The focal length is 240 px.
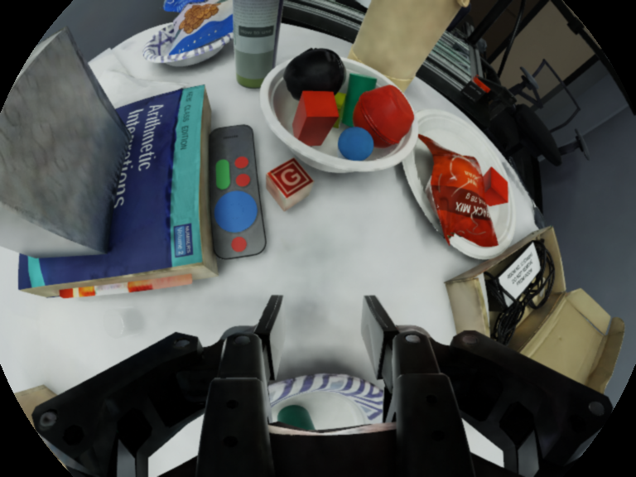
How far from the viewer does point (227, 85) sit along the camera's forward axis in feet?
0.786

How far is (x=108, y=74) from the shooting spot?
0.576 feet

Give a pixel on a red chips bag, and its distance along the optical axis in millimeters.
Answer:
(464, 189), 209 millimeters

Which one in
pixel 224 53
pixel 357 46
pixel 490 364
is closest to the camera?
pixel 490 364

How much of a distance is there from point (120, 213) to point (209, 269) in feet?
0.297

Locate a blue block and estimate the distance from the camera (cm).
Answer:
[358,142], 17.9 cm

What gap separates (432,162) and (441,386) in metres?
0.291

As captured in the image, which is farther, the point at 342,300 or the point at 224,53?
the point at 224,53

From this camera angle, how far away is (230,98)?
0.773ft

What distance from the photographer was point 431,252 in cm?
23.8

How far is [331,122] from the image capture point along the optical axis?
19.1 cm

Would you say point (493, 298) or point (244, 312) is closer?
point (244, 312)

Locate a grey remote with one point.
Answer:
[234, 191]

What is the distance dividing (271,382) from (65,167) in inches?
8.87

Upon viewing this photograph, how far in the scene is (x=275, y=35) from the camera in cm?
17.7

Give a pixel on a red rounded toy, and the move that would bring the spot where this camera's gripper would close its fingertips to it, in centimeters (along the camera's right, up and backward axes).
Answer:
[370, 110], offset (4.3, 14.8, -7.2)

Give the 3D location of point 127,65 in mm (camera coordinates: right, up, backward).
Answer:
(-317, 289, -221)

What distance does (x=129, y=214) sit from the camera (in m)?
0.143

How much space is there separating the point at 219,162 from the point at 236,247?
0.280 feet

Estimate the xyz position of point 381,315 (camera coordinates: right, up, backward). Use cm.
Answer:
(2.4, -3.0, -8.5)

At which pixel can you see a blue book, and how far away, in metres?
(166, 171), 0.157 metres

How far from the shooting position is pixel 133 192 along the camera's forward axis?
0.483 feet
